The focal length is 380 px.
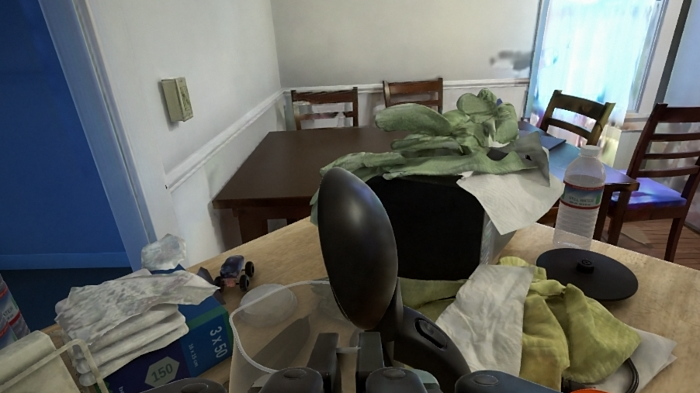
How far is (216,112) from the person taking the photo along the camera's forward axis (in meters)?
1.530

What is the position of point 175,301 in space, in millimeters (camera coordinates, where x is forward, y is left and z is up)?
(438, 197, -120)

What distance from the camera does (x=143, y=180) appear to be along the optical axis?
0.975 meters

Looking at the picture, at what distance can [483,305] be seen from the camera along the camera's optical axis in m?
0.448

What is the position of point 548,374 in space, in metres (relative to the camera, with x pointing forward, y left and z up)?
(0.408, -0.218, -0.196)

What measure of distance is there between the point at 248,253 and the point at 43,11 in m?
0.647

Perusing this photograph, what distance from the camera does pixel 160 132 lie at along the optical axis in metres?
1.099

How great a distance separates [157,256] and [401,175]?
356 millimetres

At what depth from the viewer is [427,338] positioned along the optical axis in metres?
0.285

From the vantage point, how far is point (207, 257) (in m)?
1.373

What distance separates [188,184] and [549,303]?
1.106 metres

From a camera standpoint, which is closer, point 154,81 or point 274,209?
point 154,81

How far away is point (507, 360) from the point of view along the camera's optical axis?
1.335 feet

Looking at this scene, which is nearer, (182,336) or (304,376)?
(304,376)

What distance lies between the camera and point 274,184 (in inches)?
59.01

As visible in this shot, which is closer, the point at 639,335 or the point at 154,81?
the point at 639,335

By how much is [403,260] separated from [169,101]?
881 mm
